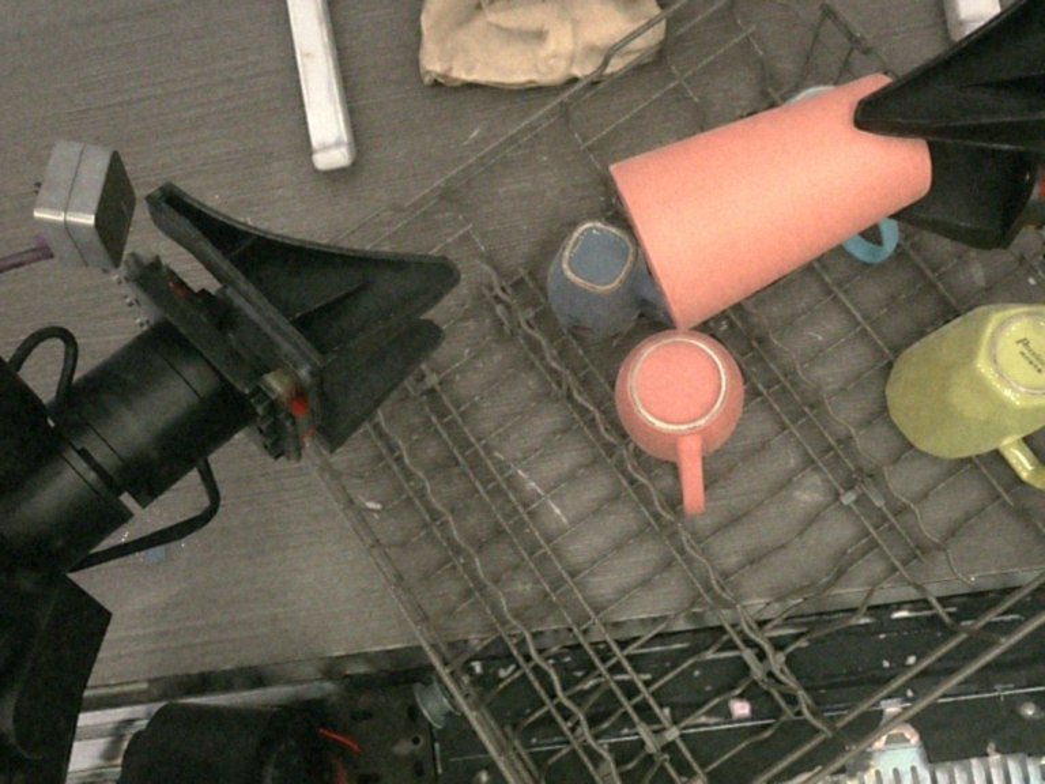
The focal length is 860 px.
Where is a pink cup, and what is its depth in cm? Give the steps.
Position in the image: (774, 185)
Edges: (750, 117), (811, 259)
Size in pixels = √((811 - 750)² + (259 - 117)²) = 155 px
Real size ≈ 7.1 cm
Distance from the camera = focal length · real size / size in pixels = 860 · 7.1 / 155 = 39.4 cm
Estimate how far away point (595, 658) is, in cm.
57.5
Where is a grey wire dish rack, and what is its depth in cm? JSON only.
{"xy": [449, 692], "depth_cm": 51.3}
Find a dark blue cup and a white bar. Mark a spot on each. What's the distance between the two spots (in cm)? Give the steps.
Dark blue cup: at (599, 300), depth ≈ 54.3 cm
White bar: at (319, 61), depth ≈ 67.0 cm
Gap across the image ≈ 28.7 cm
Depth gap = 67.0 - 54.3 = 12.7 cm
Distance = √(gap across the image² + depth gap²) = √(28.7² + 12.7²) = 31.4 cm
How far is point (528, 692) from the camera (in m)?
0.589
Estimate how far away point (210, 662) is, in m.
0.621
